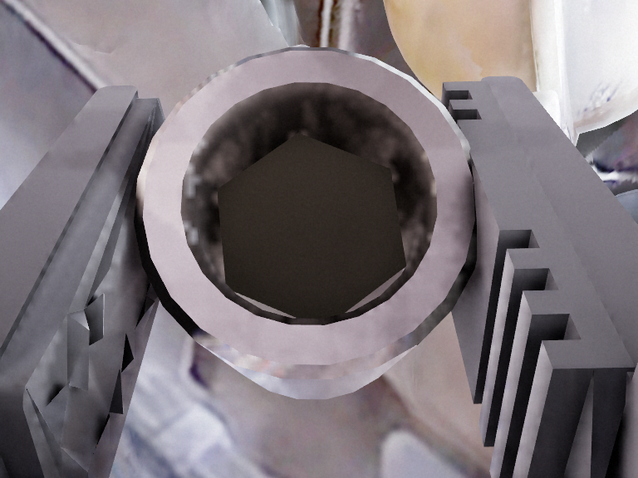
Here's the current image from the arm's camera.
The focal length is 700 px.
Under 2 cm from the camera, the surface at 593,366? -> No
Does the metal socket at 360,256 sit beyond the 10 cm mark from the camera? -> No
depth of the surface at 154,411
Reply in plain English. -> Close to 18.2 cm.
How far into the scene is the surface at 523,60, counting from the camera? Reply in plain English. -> Looks like 24.0 cm.
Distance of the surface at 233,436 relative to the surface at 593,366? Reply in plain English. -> Looks like 16.1 cm.
